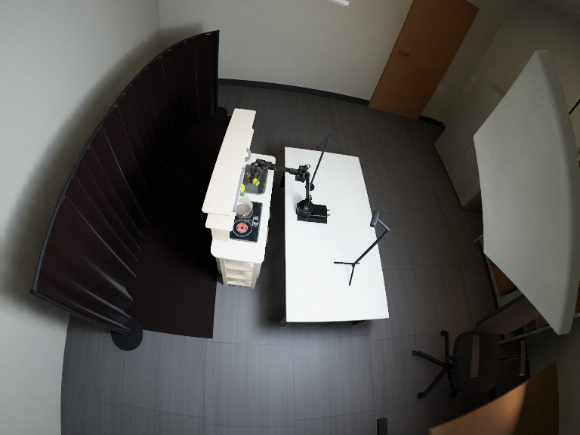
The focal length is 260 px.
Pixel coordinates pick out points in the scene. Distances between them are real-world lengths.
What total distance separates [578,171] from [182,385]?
2.011 metres

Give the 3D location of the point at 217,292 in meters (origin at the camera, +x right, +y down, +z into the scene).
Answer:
(-0.522, 0.544, 1.790)

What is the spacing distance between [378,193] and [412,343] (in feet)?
4.939

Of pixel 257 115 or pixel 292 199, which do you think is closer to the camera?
pixel 292 199

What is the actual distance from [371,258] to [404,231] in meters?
0.952

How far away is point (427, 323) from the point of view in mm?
1915

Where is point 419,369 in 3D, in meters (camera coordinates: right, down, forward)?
(1.050, 1.233, 1.688)

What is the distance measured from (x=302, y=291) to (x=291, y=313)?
0.151 m

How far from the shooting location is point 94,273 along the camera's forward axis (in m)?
1.105

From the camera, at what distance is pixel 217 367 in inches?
59.37

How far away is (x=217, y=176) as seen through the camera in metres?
1.133

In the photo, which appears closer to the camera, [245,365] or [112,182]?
[112,182]

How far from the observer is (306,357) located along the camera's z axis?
1.650m

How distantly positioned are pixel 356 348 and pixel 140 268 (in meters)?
1.733

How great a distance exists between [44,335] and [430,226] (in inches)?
138.08

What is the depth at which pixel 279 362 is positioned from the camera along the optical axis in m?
1.604

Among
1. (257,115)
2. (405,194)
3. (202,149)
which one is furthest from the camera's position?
(257,115)

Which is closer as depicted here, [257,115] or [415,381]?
[415,381]

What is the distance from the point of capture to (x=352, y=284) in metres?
1.530

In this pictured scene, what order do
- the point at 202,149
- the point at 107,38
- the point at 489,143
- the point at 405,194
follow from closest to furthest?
1. the point at 489,143
2. the point at 107,38
3. the point at 202,149
4. the point at 405,194

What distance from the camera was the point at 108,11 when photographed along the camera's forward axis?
128.5cm

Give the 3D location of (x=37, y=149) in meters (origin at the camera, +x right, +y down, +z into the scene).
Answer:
(-1.545, -0.413, 1.025)

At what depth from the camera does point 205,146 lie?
2.506 m
